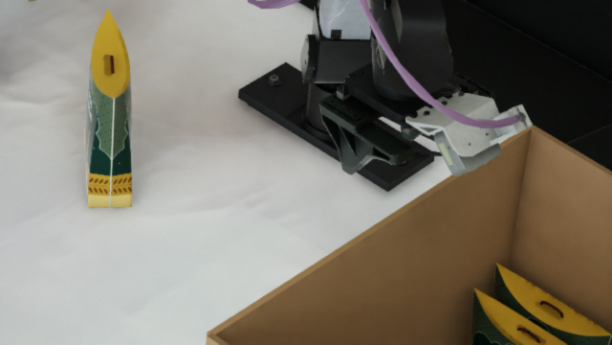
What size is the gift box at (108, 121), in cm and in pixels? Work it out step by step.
Actual size ≈ 19.4 cm
Edges: (108, 9), (108, 207)
Size in pixels = 207 − 9 = 198 px
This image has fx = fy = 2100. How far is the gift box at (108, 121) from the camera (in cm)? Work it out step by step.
Depth = focal length × actual size / size in pixels = 2100 × 19.4 / 198 = 205.8 cm
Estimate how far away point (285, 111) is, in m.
2.18
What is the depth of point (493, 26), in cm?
290.4
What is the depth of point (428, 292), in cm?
204.0
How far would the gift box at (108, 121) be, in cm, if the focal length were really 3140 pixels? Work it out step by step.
Depth = focal length × actual size / size in pixels = 3140 × 19.4 / 198 = 307.7 cm
